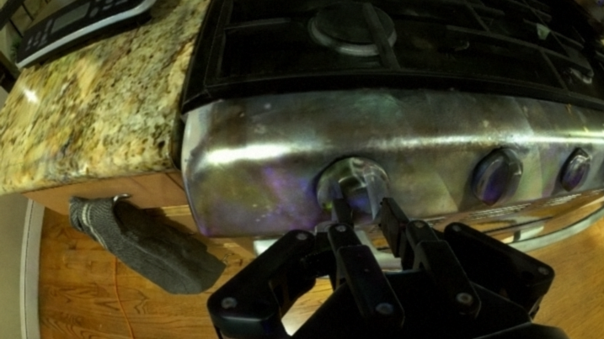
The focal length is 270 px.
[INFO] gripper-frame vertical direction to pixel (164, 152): up
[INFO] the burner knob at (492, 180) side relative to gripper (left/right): right
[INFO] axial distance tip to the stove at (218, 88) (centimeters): 4.0
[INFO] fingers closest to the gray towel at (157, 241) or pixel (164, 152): pixel (164, 152)
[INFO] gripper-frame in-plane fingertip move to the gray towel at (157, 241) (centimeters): left: 28.7, down: 14.2
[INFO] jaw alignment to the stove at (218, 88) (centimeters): left: 9.8, up: 7.9
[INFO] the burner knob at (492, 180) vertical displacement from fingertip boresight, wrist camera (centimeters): up: 1.5
